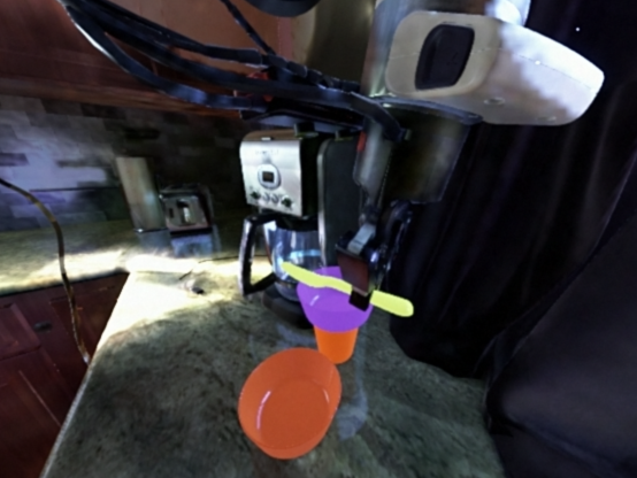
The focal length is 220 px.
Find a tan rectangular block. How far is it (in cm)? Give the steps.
Position in the image: (136, 195)
Edge pixels: (131, 157), (151, 228)
Apparent span = √((151 - 131)² + (228 - 157)²) = 74 px
True span ≈ 27.3 cm
Distance from the camera = focal length · true span / apparent span = 220 · 27.3 / 74 = 81.2 cm
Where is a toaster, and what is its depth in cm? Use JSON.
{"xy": [186, 216], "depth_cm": 85.0}
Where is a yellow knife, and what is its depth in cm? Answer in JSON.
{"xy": [291, 271], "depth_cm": 27.4}
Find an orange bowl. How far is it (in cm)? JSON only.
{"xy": [298, 403], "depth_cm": 29.2}
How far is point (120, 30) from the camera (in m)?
0.084
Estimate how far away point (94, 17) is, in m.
0.082
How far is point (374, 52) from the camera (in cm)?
12.9
